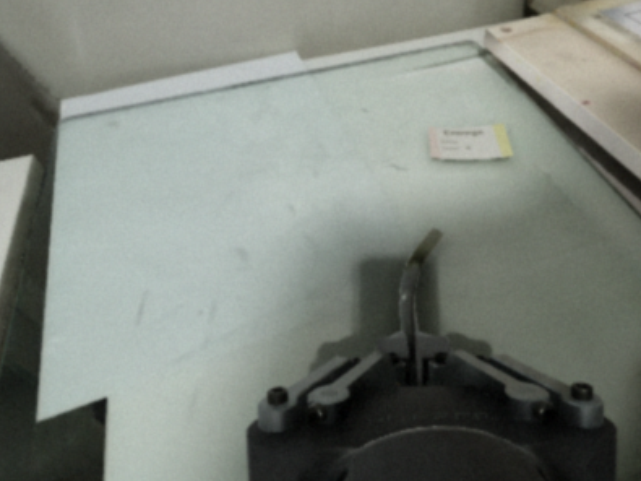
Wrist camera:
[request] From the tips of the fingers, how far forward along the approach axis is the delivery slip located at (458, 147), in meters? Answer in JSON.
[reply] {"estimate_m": 0.114}
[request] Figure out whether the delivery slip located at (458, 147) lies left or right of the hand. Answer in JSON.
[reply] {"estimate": "right"}
